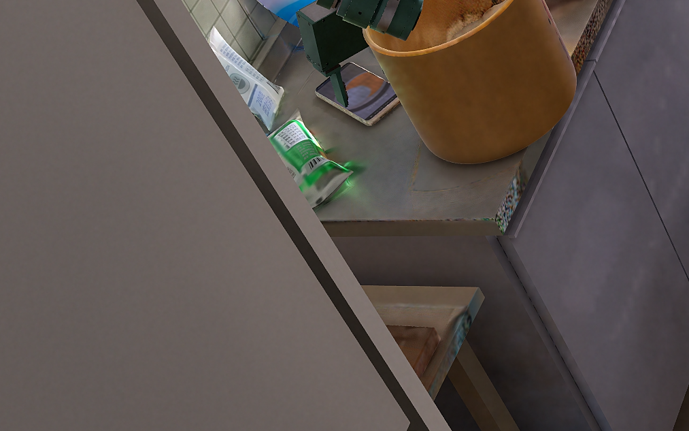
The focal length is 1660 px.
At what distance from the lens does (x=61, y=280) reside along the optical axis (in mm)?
871

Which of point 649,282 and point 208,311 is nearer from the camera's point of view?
point 208,311

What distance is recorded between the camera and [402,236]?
90.21 inches

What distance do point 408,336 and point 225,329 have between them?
1265 millimetres

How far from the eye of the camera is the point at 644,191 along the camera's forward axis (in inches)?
101.19

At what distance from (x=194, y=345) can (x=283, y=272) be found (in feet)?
0.308

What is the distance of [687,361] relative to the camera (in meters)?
2.695

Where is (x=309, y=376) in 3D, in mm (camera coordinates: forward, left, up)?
(1046, 22, -101)

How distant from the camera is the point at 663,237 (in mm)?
2625

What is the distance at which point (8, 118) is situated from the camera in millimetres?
842

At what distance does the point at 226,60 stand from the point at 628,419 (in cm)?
81.9

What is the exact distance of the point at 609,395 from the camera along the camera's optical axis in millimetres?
2463

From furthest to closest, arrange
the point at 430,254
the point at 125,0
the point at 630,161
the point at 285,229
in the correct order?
1. the point at 630,161
2. the point at 430,254
3. the point at 285,229
4. the point at 125,0

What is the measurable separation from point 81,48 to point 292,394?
0.885 feet

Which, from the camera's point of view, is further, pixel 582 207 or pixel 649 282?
pixel 649 282

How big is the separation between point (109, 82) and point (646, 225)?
1777 millimetres

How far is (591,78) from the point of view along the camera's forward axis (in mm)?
2429

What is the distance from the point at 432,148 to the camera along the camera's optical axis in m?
2.301

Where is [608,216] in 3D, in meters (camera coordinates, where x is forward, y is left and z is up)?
(2.469, -0.392, -0.002)

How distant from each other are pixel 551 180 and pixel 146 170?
1.458 meters

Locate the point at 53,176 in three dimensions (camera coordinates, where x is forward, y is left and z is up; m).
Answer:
(0.867, 0.152, 0.021)

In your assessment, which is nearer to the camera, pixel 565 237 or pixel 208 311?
pixel 208 311

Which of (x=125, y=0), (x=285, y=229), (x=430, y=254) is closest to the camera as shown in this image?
(x=125, y=0)
